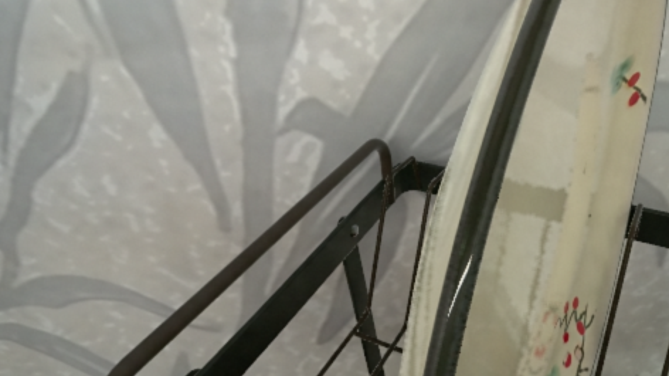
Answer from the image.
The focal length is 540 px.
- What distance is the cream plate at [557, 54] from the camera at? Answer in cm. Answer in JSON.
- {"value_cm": 11.9}
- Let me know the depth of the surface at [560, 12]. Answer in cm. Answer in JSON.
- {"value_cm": 11.1}
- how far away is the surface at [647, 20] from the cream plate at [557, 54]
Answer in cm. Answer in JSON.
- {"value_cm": 7.6}
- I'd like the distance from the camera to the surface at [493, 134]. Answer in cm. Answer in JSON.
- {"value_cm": 5.9}
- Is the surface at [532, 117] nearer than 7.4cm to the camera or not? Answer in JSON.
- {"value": false}
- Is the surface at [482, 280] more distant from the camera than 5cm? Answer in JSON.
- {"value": true}
